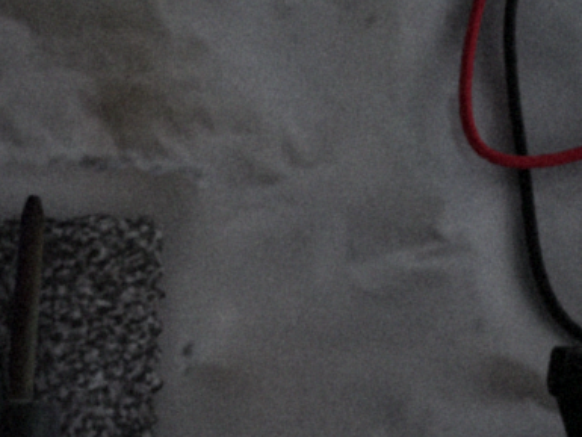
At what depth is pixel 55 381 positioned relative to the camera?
22.1 centimetres

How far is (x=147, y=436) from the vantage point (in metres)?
0.217

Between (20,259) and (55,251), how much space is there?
0.014 m

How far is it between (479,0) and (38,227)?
135mm

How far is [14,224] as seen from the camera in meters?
0.234

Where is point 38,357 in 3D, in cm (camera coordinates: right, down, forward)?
(-6.2, 3.4, 22.3)

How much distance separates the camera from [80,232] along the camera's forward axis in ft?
0.766

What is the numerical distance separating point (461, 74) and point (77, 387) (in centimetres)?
12.7

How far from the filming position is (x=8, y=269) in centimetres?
23.0

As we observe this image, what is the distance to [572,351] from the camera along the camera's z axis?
10.2 cm

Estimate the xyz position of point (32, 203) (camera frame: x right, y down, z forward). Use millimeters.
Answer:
(-63, -4, 224)

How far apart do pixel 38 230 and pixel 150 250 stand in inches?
1.11

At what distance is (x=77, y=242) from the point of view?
23.3cm

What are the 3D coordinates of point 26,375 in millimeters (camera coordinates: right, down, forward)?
(-61, 36, 209)

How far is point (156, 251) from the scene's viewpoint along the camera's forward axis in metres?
0.232

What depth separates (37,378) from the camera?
0.221m

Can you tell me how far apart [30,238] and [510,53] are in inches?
5.34
